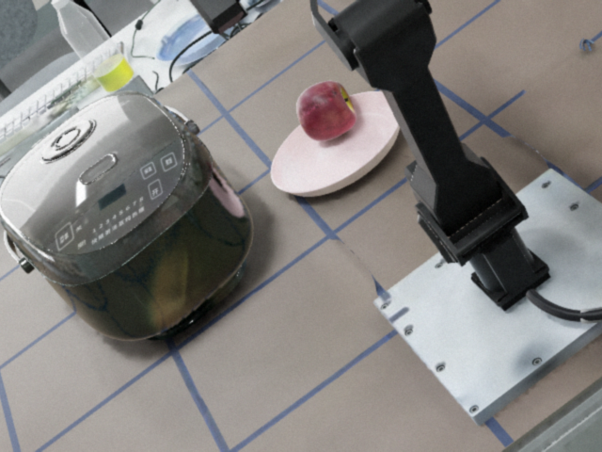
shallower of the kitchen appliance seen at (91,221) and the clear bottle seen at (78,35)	the kitchen appliance
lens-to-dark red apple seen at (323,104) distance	169 cm
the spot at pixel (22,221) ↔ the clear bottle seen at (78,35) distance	96 cm
